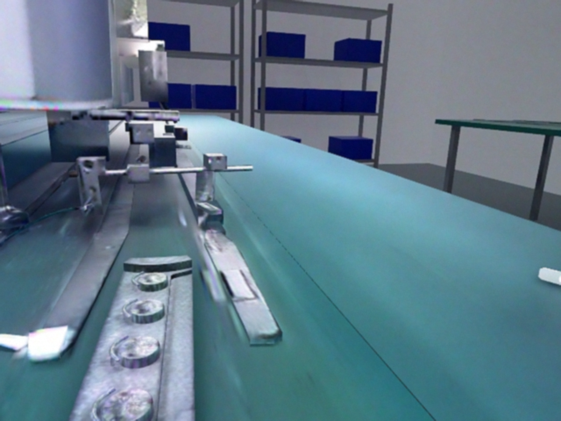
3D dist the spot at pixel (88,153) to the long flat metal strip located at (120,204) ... 8.2 cm.
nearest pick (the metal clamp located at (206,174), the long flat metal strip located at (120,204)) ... The metal clamp.
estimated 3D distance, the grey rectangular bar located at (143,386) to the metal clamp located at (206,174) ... 22.0 cm.
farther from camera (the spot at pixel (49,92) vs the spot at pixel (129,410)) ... The spot at pixel (49,92).
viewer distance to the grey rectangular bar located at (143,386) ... 14.4 cm.
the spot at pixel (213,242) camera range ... 30.5 cm.
